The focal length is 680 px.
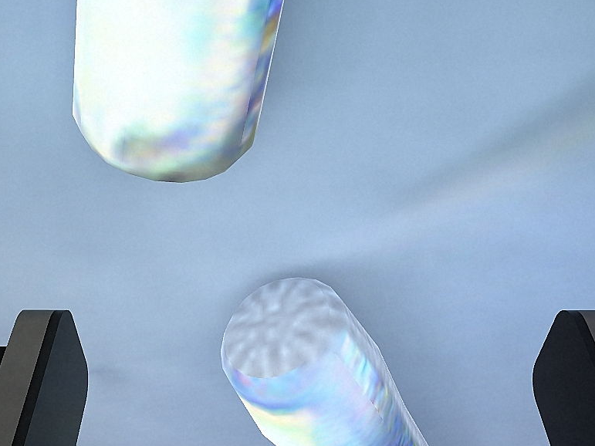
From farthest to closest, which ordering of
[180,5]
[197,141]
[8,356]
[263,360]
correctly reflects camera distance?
[263,360]
[197,141]
[180,5]
[8,356]

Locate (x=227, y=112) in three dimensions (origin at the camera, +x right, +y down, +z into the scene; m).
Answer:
(-0.015, -0.024, 0.146)

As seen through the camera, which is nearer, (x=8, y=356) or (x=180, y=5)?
(x=8, y=356)

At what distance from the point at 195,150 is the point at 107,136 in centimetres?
1.9

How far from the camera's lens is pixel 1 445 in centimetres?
8.6

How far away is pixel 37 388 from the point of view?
0.304 ft

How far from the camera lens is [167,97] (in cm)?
13.8

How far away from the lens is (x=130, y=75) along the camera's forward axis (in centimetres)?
13.6

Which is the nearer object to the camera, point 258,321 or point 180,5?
point 180,5

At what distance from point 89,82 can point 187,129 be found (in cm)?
2.3

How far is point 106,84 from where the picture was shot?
5.49 inches

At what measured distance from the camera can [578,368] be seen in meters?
0.10

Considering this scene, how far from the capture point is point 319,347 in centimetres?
20.9

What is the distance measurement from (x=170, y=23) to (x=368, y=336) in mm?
143

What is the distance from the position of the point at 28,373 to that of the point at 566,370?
8.0cm

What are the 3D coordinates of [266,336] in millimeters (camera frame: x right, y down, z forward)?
(-10, 36, 216)

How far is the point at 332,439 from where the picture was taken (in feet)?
0.74
